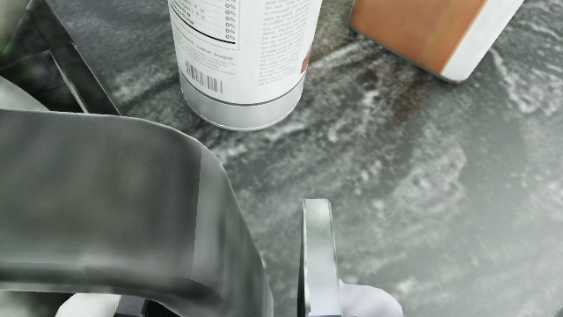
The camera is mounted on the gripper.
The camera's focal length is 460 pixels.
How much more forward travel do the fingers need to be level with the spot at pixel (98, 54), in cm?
18.5 cm
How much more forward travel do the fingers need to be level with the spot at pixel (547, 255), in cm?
9.2 cm
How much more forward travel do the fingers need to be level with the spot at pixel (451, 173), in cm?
13.2 cm
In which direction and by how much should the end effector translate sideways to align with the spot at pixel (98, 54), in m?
left: 0.105 m
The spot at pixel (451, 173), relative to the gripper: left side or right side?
right
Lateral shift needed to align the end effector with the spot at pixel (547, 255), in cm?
right: 15.8 cm
